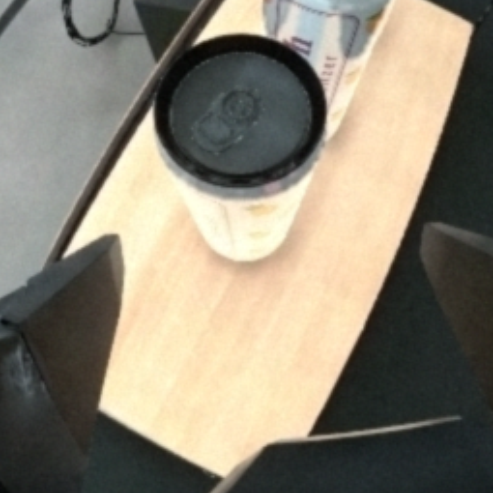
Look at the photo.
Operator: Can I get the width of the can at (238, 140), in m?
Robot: 0.054
